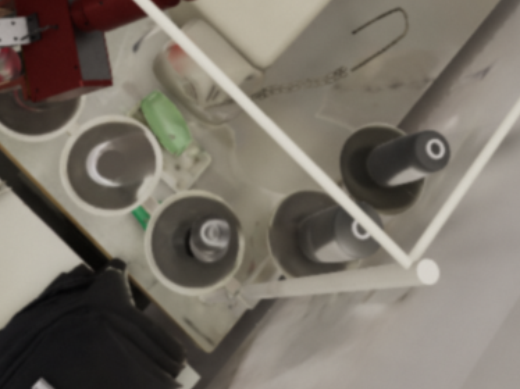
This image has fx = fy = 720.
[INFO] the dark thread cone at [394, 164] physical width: 56 millimeters
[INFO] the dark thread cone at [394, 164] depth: 873 millimeters
